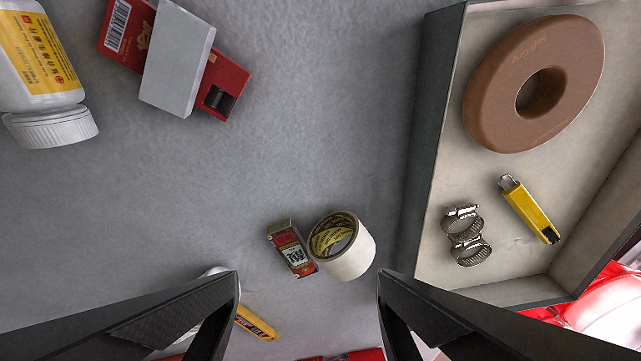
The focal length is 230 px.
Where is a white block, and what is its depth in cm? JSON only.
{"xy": [179, 29], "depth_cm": 11.1}
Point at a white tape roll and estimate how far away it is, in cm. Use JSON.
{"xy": [355, 265], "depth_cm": 17.5}
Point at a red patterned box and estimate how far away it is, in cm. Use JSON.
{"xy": [286, 245], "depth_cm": 20.6}
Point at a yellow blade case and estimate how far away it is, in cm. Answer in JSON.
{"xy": [251, 326], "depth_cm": 26.4}
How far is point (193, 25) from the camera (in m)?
0.11
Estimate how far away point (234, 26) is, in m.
0.13
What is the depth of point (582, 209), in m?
0.25
